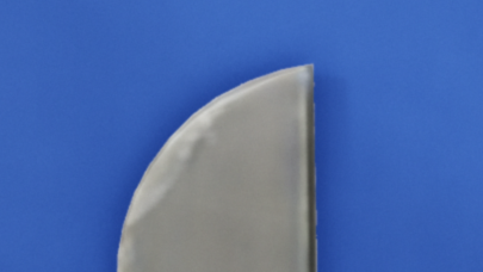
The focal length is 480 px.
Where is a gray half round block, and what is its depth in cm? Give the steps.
Pixel: (209, 186)
Edge pixels: (123, 227), (316, 227)
Apparent size = 316 - 123 = 193 px
Real size ~ 4.6 cm
Depth = focal length * real size / apparent size = 480 * 4.6 / 193 = 11.4 cm
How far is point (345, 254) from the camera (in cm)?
13.8
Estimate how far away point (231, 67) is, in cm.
13.1
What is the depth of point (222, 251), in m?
0.114
